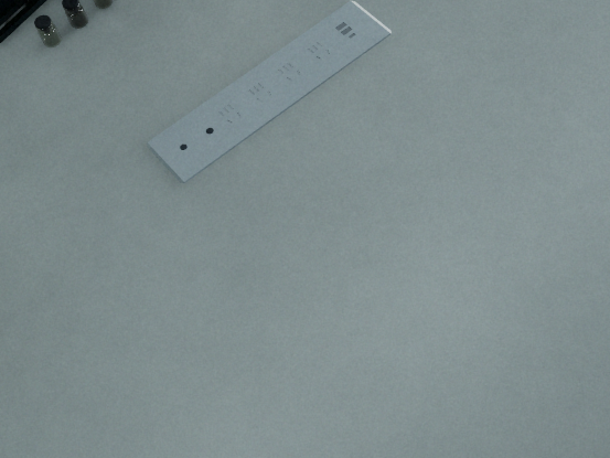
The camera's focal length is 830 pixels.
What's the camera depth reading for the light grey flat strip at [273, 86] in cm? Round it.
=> Around 92 cm.
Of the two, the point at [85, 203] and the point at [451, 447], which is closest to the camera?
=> The point at [451, 447].
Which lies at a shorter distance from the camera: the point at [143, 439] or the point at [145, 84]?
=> The point at [143, 439].
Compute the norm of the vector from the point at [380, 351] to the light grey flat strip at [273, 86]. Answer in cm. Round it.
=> Around 33 cm.
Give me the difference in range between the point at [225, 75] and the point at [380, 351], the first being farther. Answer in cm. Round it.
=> Around 18 cm.
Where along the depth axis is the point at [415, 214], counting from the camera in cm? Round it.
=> Around 83 cm.
